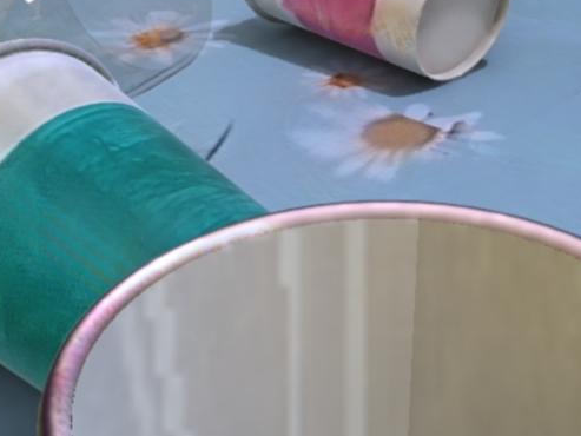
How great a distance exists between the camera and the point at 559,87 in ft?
1.381

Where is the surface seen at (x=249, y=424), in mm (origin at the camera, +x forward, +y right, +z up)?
(163, -6, -30)

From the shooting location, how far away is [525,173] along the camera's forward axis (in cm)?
36.1

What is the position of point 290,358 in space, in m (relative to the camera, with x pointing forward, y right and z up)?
(0.162, 0.000, -0.020)

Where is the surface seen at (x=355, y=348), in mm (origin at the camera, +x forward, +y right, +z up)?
(164, 9, -19)

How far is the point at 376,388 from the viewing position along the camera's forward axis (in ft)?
0.547

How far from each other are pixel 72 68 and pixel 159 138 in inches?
1.30

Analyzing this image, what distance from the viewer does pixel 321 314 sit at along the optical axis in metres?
0.160

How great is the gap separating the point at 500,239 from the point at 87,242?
0.313ft

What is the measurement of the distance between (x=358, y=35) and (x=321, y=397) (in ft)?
0.908

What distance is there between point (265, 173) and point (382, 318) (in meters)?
0.207

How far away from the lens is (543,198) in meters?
0.346

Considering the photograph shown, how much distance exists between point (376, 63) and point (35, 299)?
0.836 feet

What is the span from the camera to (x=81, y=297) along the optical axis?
215mm

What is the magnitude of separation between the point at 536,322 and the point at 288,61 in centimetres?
31.0

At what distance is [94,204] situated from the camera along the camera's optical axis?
0.728ft

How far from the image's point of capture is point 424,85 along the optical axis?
427 millimetres

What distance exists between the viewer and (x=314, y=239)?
0.509 feet
